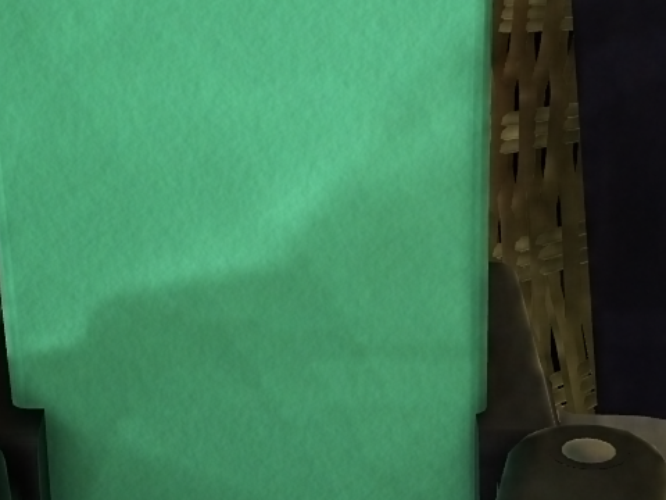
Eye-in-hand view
How far from the camera would you say the spot at pixel column 17, row 478 is?
Options: 10.7cm | 23.6cm | 7.3cm | 15.9cm

15.9cm

What depth does the camera see the spot at pixel column 186, row 32 at?
Options: 14.9cm | 7.2cm

14.9cm

For this photo, is the spot at pixel column 526, row 384 or the spot at pixel column 555, row 374 closer to the camera?
Options: the spot at pixel column 526, row 384 | the spot at pixel column 555, row 374

the spot at pixel column 526, row 384

How far off is the spot at pixel column 414, row 475 from whoever took this picture?
Options: 4.0cm | 16.5cm | 8.1cm

16.5cm

I want to know how far the spot at pixel column 339, row 274 is from the camera.
Options: 3.3cm | 7.2cm | 15.7cm

15.7cm

the camera and the spot at pixel column 350, row 328 less than 30cm apart?
Options: No | Yes

Yes

Based on this photo, what's the distance between the spot at pixel column 526, row 384 and the spot at pixel column 339, row 274?
Options: 4.0cm | 2.0cm

2.0cm

How far is the spot at pixel column 414, row 475 away from the spot at pixel column 350, row 328, in cm?

1.4cm

